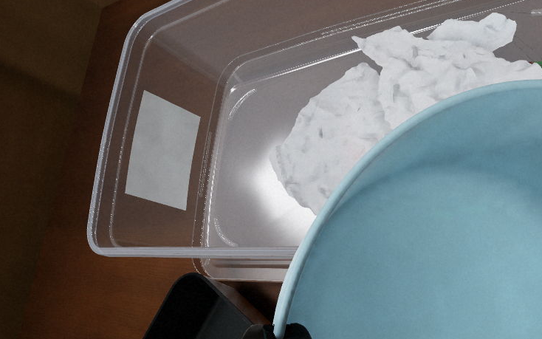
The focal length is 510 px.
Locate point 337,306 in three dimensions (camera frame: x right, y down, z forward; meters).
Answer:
(0.017, 0.036, 0.134)

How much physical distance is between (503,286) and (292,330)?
0.279 ft

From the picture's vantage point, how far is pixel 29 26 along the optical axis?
59.5cm

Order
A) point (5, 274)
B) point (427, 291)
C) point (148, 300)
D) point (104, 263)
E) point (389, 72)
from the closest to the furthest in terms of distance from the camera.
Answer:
point (427, 291), point (389, 72), point (148, 300), point (104, 263), point (5, 274)

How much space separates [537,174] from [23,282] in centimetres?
56.9

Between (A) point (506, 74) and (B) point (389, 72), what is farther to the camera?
(B) point (389, 72)

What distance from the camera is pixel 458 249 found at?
0.144 m

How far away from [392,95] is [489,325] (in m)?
0.193

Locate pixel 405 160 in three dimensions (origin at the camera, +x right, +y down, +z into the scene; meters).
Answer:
(0.034, -0.002, 0.128)

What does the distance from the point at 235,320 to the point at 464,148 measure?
0.286m

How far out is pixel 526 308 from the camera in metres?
0.146

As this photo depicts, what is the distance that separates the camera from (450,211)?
0.144 meters

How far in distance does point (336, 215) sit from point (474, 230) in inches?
1.68

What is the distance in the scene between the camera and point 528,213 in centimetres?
14.8

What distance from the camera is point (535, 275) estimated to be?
0.147 metres

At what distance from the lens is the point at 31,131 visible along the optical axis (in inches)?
23.16

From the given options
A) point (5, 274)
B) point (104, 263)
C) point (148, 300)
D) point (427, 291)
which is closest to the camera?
point (427, 291)

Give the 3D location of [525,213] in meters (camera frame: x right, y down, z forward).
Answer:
(0.073, 0.013, 0.148)

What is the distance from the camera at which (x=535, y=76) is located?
26.2cm

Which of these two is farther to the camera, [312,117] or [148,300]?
[148,300]

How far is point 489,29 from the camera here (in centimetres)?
30.3

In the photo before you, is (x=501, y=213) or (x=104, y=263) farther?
(x=104, y=263)

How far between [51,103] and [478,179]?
0.569m
